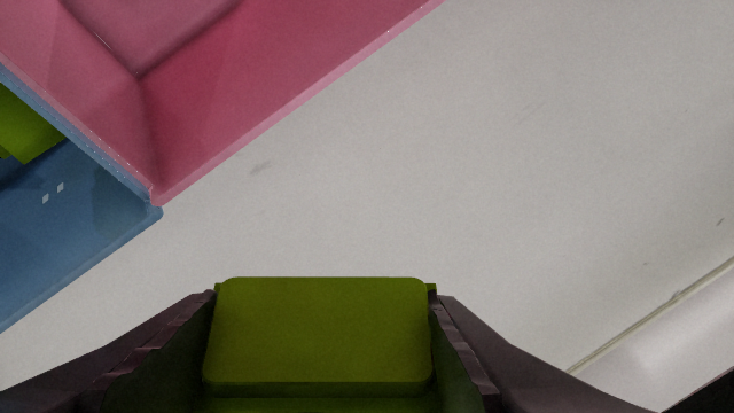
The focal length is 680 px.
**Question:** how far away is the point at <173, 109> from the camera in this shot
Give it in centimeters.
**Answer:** About 21.3 centimeters.

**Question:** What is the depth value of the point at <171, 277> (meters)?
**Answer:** About 0.303 meters.

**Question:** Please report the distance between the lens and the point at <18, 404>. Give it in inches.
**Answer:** About 3.1 inches.

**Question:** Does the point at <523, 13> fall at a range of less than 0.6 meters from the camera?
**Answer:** Yes.

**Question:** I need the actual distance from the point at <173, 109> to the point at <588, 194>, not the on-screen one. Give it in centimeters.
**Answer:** About 23.7 centimeters.

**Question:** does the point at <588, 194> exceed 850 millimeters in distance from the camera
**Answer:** No.

